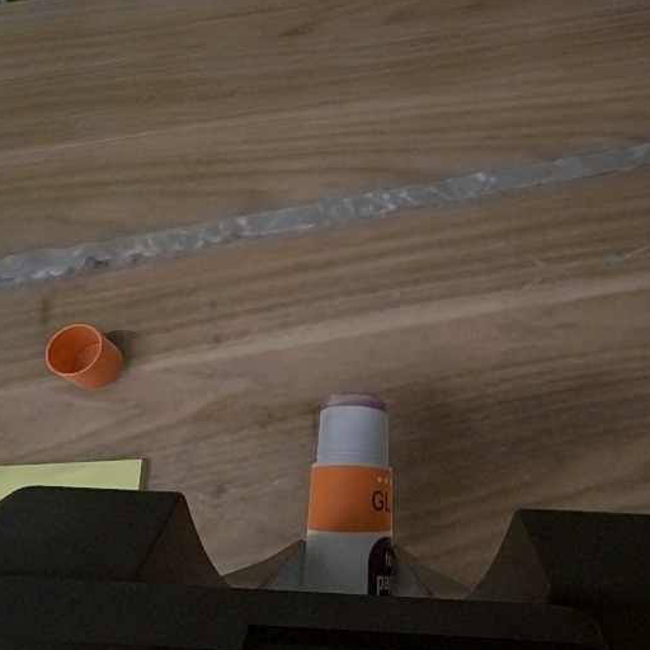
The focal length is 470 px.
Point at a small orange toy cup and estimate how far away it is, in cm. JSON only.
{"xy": [103, 359], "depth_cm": 23.6}
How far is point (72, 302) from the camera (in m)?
0.272
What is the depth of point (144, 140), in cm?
32.1
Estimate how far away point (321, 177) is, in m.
0.304
